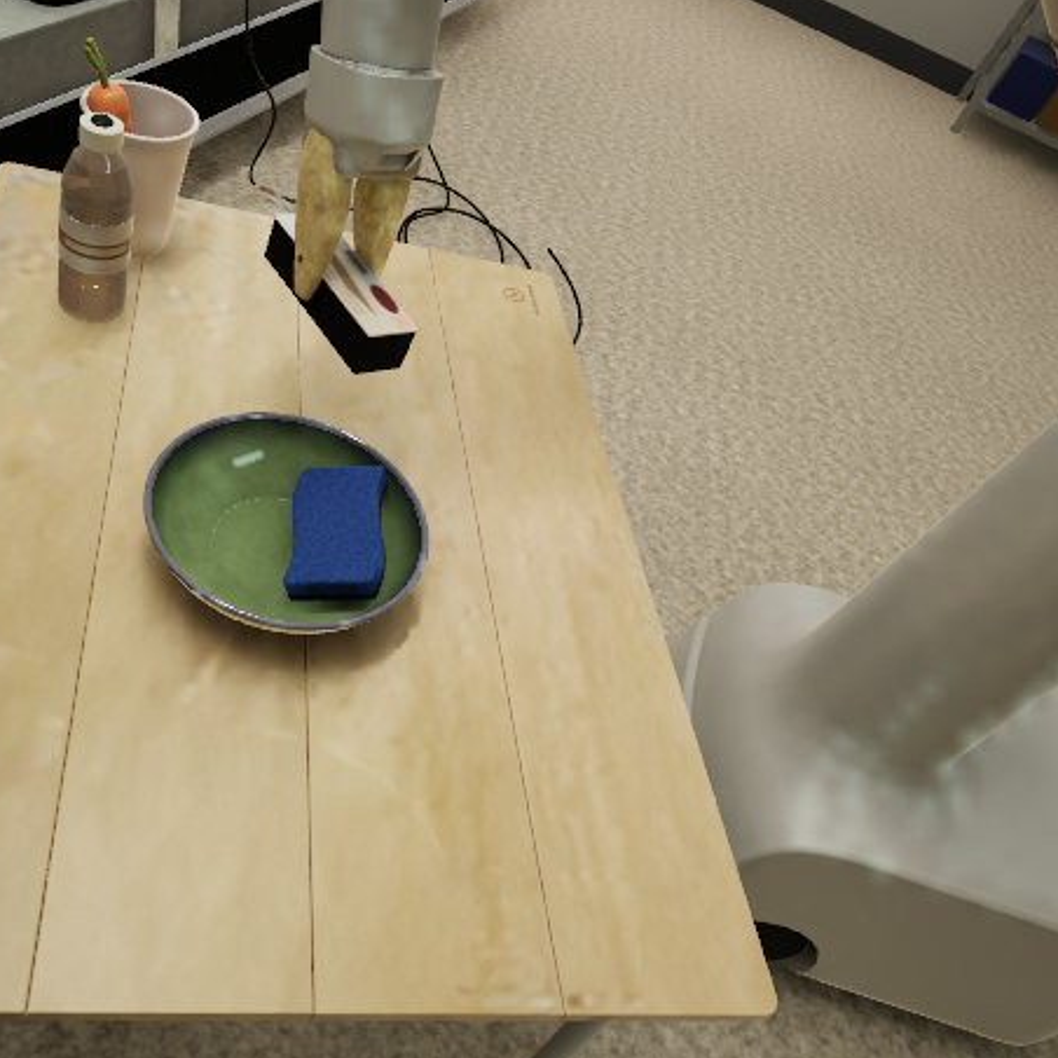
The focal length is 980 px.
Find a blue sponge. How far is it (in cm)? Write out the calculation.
Location: (326, 532)
Edges: (292, 532), (381, 534)
Span in the image = √((381 - 292)² + (534 - 532)²) = 89 px
True span ≈ 6.7 cm
Distance from the camera = focal length · true span / span in the image = 980 · 6.7 / 89 = 73.8 cm
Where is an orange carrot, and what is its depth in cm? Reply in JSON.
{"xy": [101, 99], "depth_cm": 84.5}
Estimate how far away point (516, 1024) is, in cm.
102.2
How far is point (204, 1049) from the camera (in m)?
0.928
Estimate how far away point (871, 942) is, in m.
1.016
